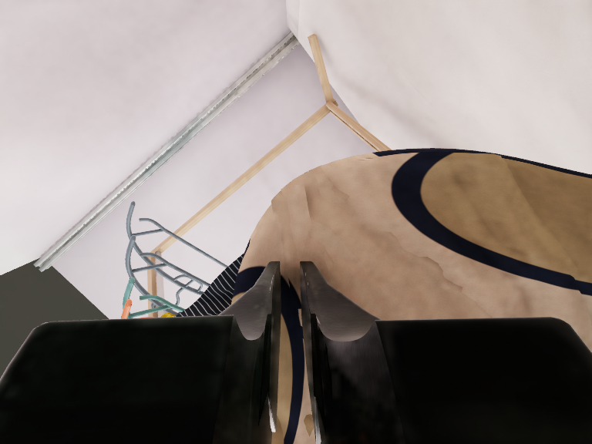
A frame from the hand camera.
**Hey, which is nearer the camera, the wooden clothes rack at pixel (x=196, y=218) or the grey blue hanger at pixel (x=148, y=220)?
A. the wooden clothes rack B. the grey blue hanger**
B.

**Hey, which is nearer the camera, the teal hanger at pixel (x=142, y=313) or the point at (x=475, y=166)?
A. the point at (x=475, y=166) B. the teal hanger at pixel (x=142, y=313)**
A.

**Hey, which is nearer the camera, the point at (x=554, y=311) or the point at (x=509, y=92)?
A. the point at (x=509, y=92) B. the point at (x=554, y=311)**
B.

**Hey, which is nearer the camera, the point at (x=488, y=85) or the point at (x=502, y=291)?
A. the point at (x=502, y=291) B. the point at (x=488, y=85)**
A.

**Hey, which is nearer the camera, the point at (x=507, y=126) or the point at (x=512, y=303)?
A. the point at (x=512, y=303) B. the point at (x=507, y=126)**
A.

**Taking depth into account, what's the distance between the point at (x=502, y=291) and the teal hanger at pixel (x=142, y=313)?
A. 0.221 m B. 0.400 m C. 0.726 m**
B.

